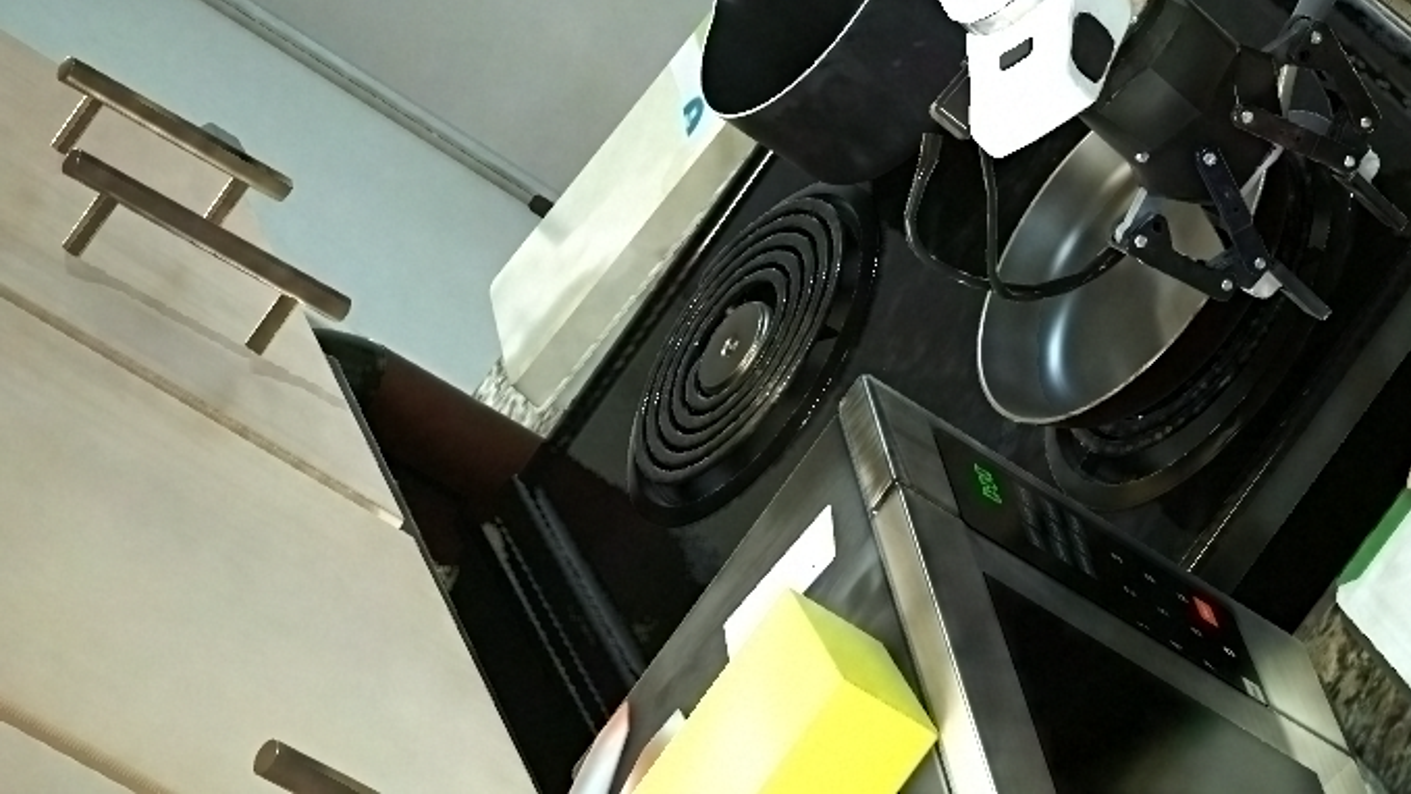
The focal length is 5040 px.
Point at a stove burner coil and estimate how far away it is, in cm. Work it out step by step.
Pixel: (728, 373)
Edge pixels: (636, 460), (841, 220)
Apparent size = sqrt((841 - 636)**2 + (460 - 220)**2) = 316 px
True size ~ 19.5 cm
Depth = focal length * true size / apparent size = 5040 * 19.5 / 316 = 311.0 cm
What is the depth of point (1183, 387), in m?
2.536
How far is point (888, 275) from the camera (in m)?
2.901
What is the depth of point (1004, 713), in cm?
208.6
